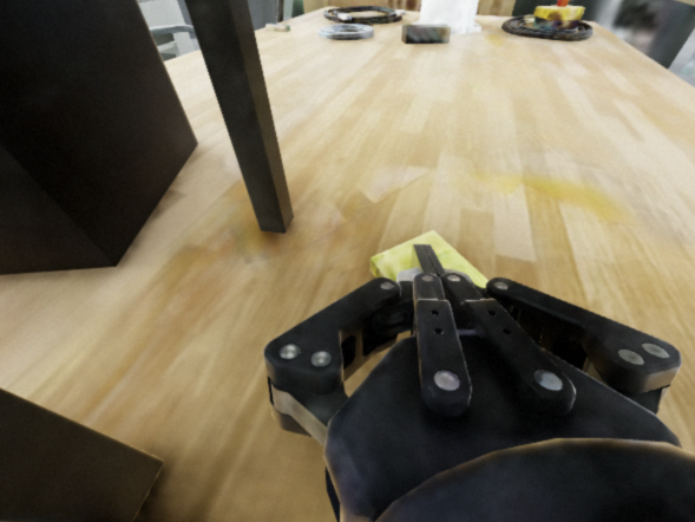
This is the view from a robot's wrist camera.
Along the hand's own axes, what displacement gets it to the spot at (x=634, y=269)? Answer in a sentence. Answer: In the gripper's frame, the offset from the fingertips to the spot at (x=634, y=269) is 150 mm to the right, 18 mm down and 17 mm forward.
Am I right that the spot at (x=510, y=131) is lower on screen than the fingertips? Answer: Nope.
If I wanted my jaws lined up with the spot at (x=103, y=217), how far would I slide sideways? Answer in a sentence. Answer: I need to move sideways to line up with the spot at (x=103, y=217), and the move is 197 mm to the left.
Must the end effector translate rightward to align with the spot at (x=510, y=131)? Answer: Yep.
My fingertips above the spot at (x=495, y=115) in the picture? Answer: Nope.
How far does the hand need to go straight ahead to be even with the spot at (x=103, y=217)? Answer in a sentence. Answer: Ignoring sideways offset, the spot at (x=103, y=217) is ahead of the fingertips along the gripper's axis by 23 mm.
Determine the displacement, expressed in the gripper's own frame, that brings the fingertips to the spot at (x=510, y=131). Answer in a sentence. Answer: Measured from the fingertips in the gripper's frame, the spot at (x=510, y=131) lies 141 mm to the right, 64 mm up and 209 mm forward.
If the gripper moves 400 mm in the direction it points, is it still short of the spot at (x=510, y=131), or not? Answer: Nope.
